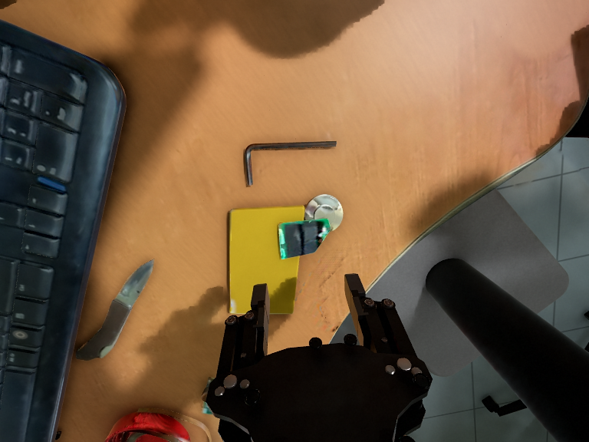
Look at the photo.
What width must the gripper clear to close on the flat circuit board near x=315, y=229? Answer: 38 millimeters
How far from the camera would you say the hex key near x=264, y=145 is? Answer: 212 millimeters
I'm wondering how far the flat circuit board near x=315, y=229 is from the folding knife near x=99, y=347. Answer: 230 millimeters
